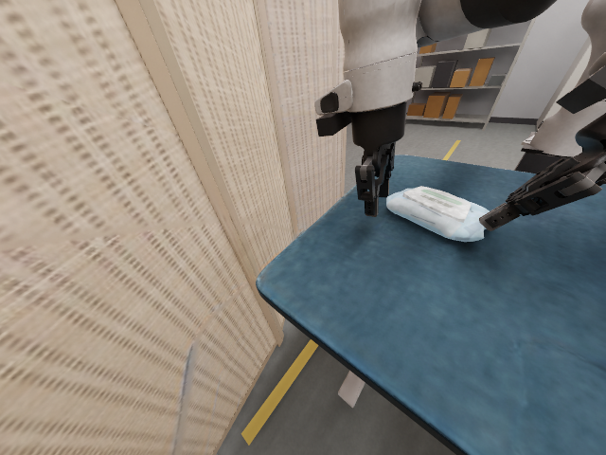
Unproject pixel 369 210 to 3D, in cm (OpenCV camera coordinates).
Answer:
(11.8, -2.9, 34.7)

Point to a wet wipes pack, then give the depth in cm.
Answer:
[439,209], 38.5 cm

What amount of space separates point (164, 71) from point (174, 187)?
0.556 feet

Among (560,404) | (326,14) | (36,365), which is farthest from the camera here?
(326,14)

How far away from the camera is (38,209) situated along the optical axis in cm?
22.0

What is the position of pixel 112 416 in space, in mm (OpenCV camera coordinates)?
(-332, 328, 342)

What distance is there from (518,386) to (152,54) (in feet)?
2.017

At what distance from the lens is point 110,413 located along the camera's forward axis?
0.339m

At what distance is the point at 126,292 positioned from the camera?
31.7cm

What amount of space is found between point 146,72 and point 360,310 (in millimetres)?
460

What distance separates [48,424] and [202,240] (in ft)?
1.033

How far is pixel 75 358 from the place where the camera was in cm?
27.9

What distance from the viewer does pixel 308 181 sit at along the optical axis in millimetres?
1094

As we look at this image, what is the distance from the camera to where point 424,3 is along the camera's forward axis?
21.8 cm

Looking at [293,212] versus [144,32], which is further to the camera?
[293,212]

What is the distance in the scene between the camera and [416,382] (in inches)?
9.05

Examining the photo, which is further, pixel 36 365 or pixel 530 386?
pixel 36 365

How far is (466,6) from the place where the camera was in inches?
7.48
